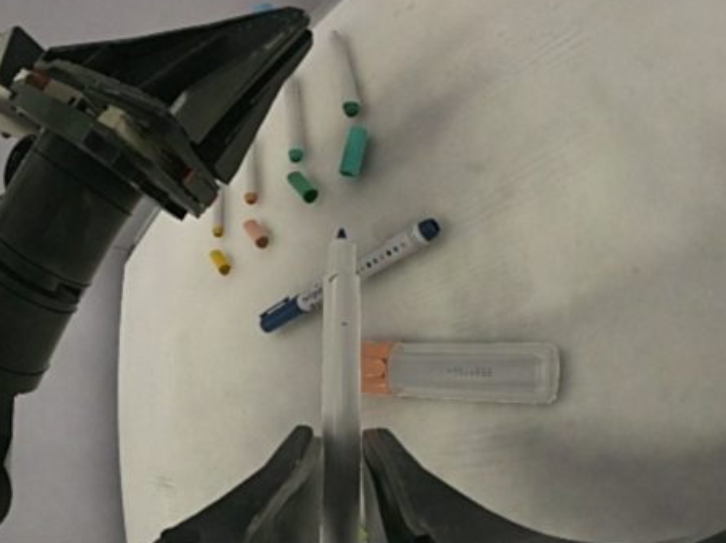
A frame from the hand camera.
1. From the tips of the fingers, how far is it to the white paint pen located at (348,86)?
23.5cm away.
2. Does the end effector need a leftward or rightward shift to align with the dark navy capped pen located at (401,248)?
The dark navy capped pen located at (401,248)? right.
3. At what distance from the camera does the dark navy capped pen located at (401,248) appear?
20.3cm.
